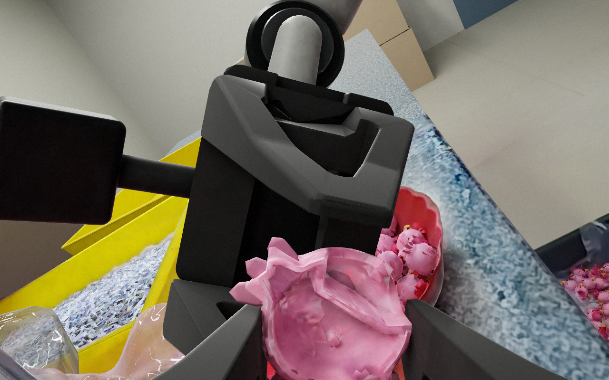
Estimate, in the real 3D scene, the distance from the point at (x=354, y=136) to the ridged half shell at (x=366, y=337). approx 6.4 centimetres
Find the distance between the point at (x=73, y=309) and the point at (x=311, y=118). Close to 89.4 centimetres.
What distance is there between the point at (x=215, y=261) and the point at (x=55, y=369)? They're about 28.8 centimetres apart.
